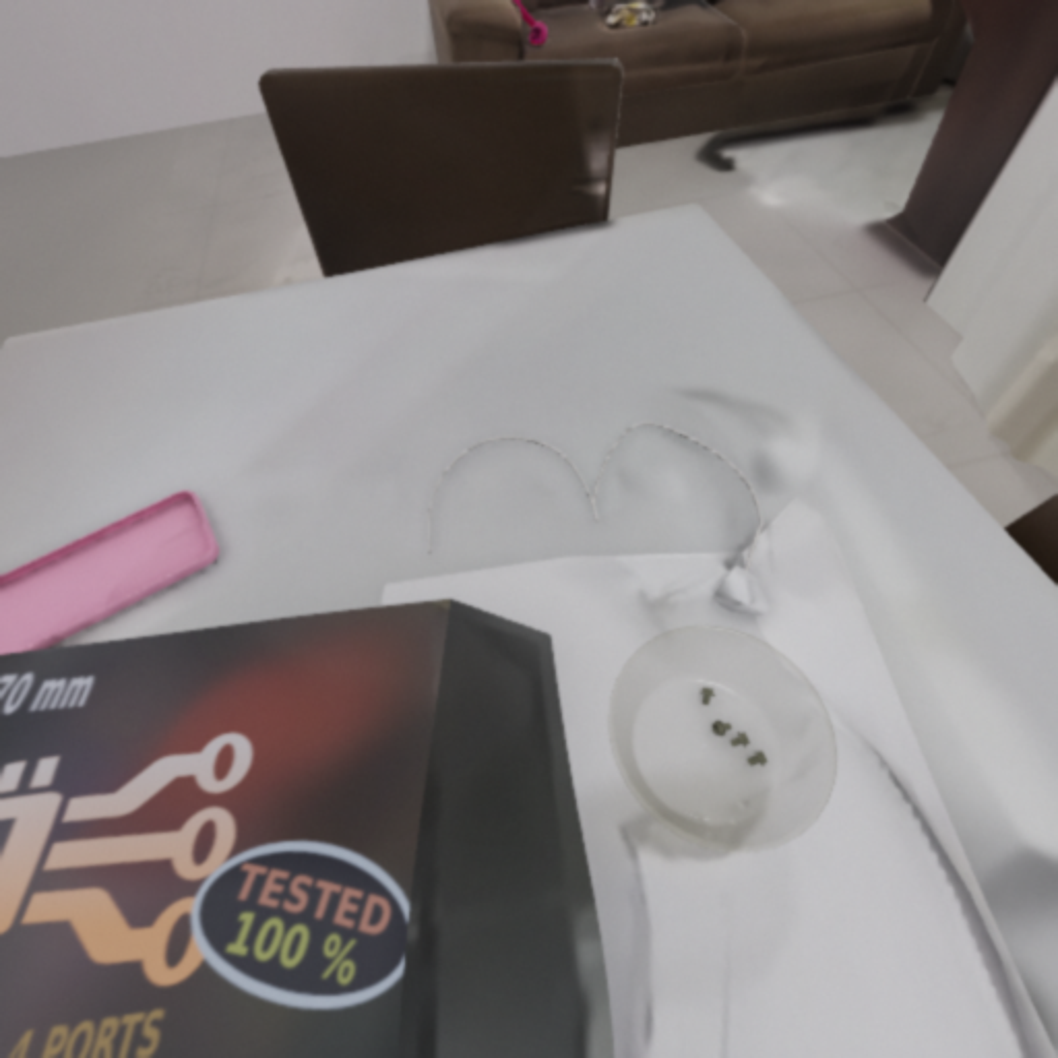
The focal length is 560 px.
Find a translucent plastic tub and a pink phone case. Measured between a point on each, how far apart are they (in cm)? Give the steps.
Translucent plastic tub: at (786, 728), depth ≈ 26.3 cm
Pink phone case: at (87, 592), depth ≈ 40.0 cm
Offset in the image plane ≈ 44.1 cm
Depth offset = 40.0 - 26.3 = 13.7 cm
Total distance = √(offset in the image plane² + depth offset²) = √(44.1² + 13.7²) = 46.2 cm
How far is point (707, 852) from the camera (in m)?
0.248
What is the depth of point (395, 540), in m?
0.409
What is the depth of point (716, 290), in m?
0.554
